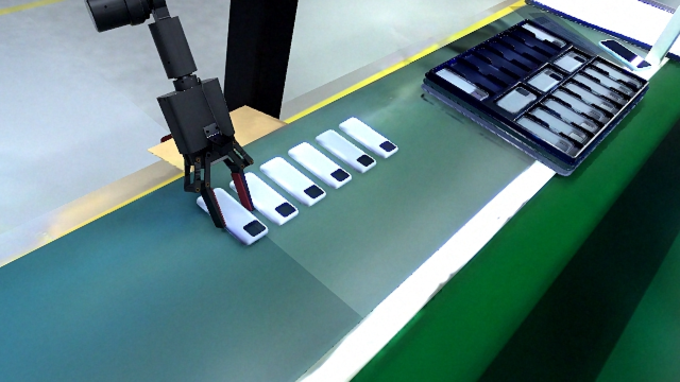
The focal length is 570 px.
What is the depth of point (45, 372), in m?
0.72
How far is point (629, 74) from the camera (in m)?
1.60
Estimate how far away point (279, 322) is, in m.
0.85
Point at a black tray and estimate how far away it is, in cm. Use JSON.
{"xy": [441, 89], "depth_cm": 136.7}
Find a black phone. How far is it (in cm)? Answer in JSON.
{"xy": [612, 49], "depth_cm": 177.2}
